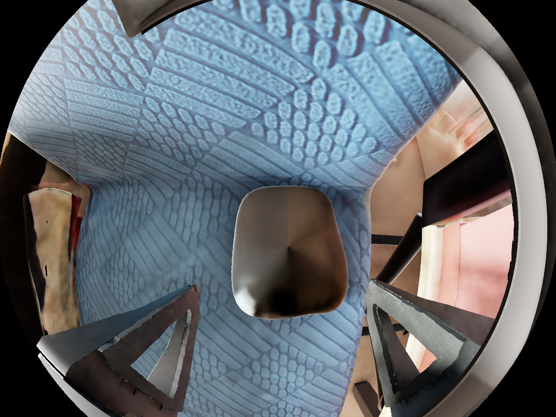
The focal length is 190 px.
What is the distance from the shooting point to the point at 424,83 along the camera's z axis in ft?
0.163

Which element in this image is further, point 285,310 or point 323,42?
point 285,310

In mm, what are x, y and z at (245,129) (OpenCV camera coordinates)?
(-20, -49, 112)

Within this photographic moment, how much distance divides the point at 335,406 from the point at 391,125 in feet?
0.844

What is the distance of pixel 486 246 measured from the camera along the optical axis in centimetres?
9.6

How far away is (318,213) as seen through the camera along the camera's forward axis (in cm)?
12.4

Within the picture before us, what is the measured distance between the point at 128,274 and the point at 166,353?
14.5 centimetres

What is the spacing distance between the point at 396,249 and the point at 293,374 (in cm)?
20.7

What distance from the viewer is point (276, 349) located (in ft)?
0.467

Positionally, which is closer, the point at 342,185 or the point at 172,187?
the point at 342,185

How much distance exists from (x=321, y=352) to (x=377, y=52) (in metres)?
0.210

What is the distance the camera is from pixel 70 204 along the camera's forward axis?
141 millimetres

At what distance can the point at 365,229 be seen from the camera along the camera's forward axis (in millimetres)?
163

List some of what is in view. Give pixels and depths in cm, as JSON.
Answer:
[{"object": "dark rounded block", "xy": [270, 233], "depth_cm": 12.1}]

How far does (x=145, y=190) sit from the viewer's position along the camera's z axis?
174mm

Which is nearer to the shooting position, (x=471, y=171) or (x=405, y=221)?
(x=471, y=171)

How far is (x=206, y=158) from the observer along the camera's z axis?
0.143m

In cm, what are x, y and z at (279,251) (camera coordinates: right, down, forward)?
(0.1, 2.6, 11.7)
